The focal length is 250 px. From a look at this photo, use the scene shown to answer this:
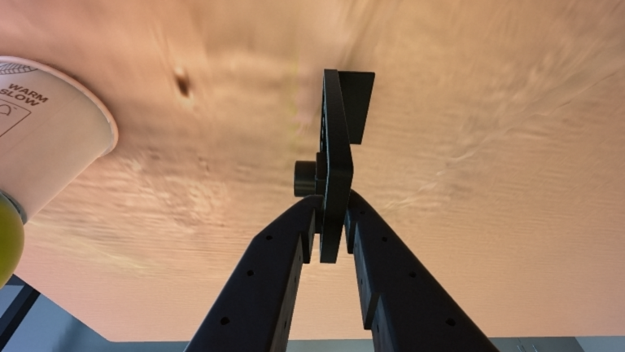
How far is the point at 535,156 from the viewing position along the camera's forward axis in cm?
18.5

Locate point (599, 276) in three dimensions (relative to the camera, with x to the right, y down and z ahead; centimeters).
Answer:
(41.5, 14.6, 36.4)

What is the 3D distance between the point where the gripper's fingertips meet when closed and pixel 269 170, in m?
0.10

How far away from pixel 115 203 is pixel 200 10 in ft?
0.54

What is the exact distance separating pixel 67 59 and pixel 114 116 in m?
0.03

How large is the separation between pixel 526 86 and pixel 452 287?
31.4 centimetres

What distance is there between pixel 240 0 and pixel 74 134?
0.335 ft

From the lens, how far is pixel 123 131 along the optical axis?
151mm

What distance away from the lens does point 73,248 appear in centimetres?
23.8

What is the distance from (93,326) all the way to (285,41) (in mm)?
529

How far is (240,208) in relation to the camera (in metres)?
0.21

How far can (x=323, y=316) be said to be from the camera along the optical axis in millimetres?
427

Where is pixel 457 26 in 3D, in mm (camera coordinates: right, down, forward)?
(69, -71, 120)

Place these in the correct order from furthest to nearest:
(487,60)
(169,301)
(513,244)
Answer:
(169,301) > (513,244) > (487,60)

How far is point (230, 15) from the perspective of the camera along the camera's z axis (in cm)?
11.2

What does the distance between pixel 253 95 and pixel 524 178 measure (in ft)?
0.71

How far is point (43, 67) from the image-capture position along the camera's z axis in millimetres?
120

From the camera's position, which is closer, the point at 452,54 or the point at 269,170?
the point at 452,54

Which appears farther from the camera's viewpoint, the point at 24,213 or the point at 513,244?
the point at 513,244

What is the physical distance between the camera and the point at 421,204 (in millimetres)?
219

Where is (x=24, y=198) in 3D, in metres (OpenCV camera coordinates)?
(-0.117, 0.009, 0.103)

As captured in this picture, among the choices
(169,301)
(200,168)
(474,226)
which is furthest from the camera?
(169,301)

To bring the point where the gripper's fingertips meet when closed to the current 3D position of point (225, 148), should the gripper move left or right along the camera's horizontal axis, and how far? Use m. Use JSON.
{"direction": "left", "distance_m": 0.051}

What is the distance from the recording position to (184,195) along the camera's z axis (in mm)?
194

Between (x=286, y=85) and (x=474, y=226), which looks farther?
(x=474, y=226)

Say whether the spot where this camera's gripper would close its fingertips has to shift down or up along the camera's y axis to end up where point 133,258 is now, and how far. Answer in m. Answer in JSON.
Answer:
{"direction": "down", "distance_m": 0.078}

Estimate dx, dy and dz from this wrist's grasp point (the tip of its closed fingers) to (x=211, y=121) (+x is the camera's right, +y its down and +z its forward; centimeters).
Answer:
(-5.4, -3.8, 6.5)
